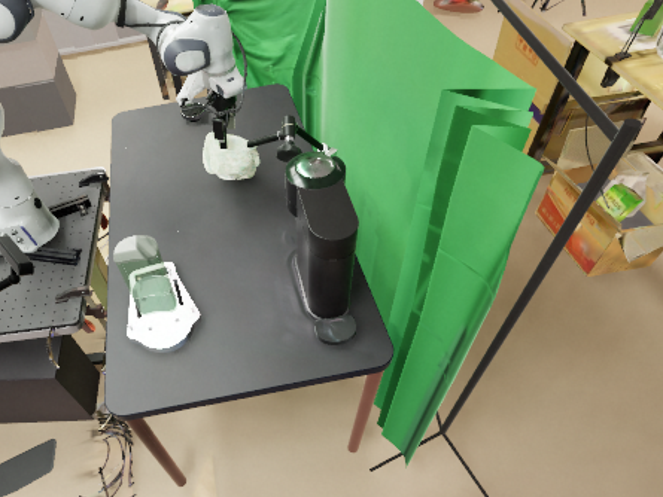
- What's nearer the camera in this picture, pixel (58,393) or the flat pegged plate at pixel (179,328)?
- The flat pegged plate at pixel (179,328)
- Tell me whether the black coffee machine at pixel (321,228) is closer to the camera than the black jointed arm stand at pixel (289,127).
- Yes
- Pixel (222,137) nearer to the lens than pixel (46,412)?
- Yes
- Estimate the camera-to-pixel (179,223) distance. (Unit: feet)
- About 5 ft
